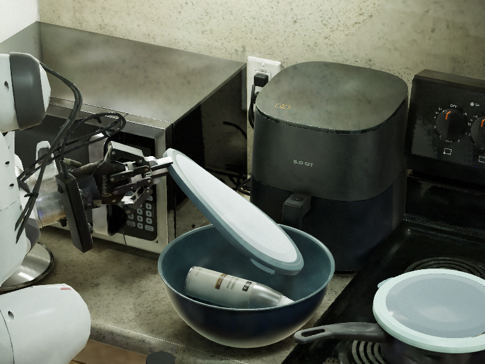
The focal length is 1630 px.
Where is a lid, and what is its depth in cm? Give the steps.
Location: (266, 249)
Endpoints: (165, 151), (297, 273)
Size in pixels = √((297 − 165)² + (273 − 151)²) = 180 px
Physical size ≈ 29.4 cm
Distance = focal length × physical size / size in pixels = 1630 × 29.4 / 180 = 266.2 cm
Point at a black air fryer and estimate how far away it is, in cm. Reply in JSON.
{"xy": [302, 144], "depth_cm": 284.0}
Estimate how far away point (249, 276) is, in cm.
286.5
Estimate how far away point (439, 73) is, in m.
2.90
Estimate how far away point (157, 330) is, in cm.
278.4
